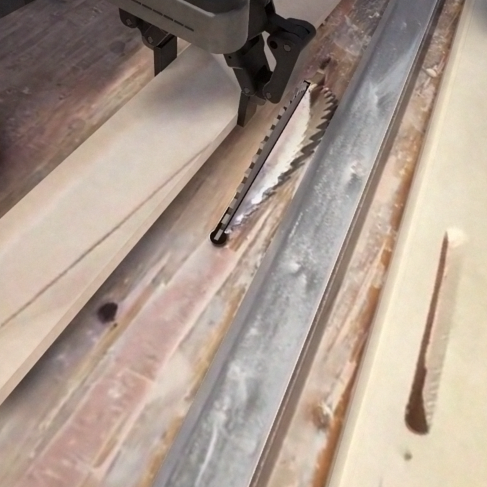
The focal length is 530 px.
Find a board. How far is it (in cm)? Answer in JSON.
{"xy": [68, 239], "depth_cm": 32.0}
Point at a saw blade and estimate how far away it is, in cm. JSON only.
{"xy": [268, 144], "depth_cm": 40.6}
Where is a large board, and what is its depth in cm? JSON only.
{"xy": [457, 233], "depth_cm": 37.3}
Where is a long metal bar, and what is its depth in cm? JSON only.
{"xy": [299, 268], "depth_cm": 37.5}
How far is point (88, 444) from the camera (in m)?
0.29
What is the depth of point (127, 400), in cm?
30.6
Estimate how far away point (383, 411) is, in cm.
29.1
